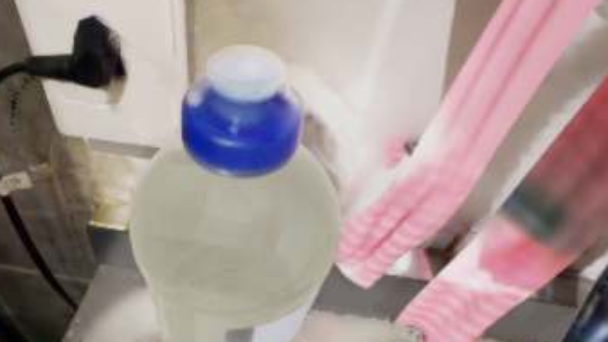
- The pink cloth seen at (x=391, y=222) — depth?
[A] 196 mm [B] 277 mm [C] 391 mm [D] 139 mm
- D
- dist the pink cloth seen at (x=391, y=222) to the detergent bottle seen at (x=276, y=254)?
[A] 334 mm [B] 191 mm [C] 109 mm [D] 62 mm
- D
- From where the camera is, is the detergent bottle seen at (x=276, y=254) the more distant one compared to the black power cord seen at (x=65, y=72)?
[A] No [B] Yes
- A
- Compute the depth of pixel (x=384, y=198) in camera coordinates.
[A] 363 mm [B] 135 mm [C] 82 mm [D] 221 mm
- B
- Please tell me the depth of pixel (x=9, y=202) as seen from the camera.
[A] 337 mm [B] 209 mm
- B
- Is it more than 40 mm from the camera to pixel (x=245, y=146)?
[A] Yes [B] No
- A
